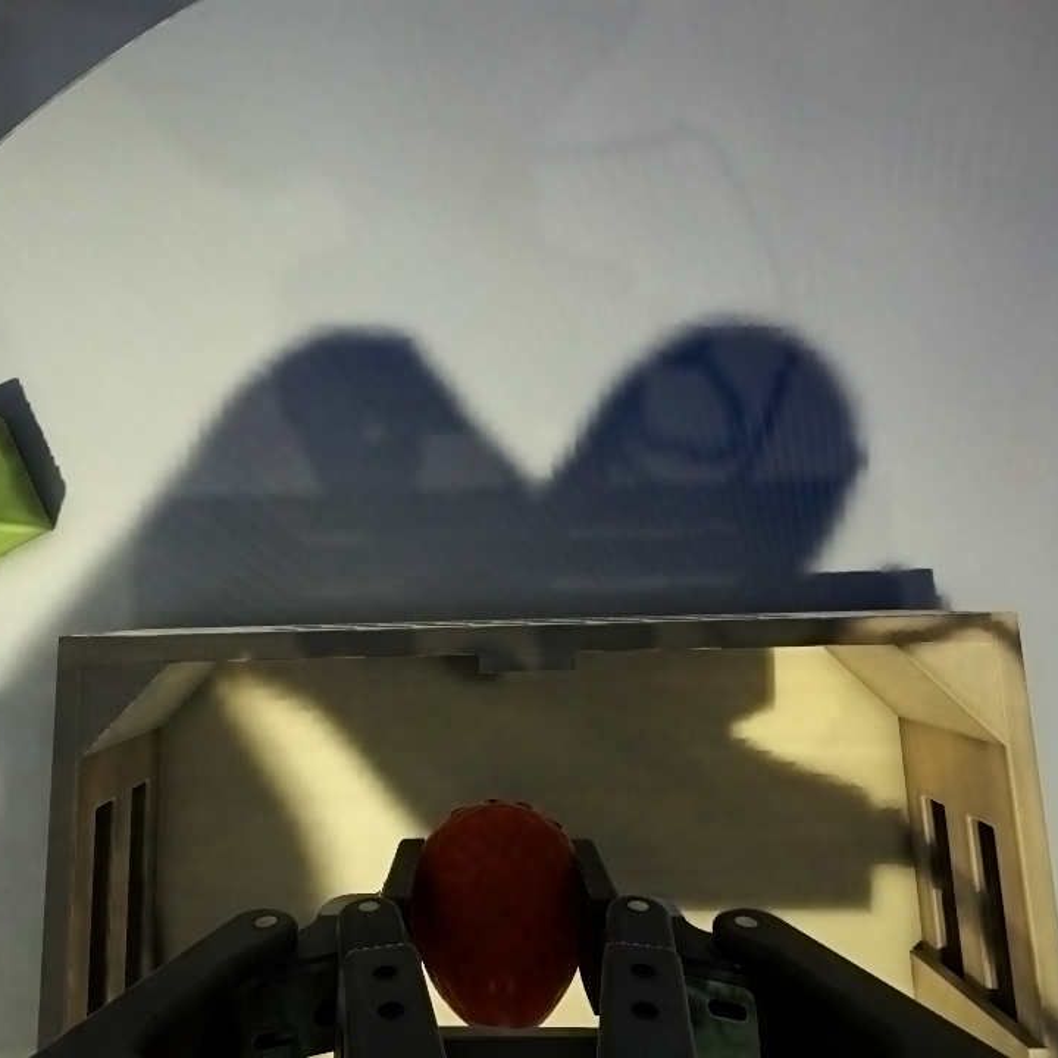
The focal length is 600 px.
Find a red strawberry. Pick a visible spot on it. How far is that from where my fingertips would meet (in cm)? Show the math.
Where the fingertips would meet: pixel (496, 877), depth ≈ 16.1 cm
Red strawberry: pixel (484, 960), depth ≈ 12.4 cm
Forward = object depth − fingertip depth = 12.4 − 16.1 = -3.7 cm
Right of the fingertips ≈ -0.4 cm
Down from the fingertips ≈ -0.5 cm
Total distance = √(forward² + right² + down²) = √((-3.7)² + (-0.4)² + (-0.5)²) = 3.8 cm
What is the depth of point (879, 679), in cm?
21.4
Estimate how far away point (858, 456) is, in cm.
24.5
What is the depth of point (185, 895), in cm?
22.4
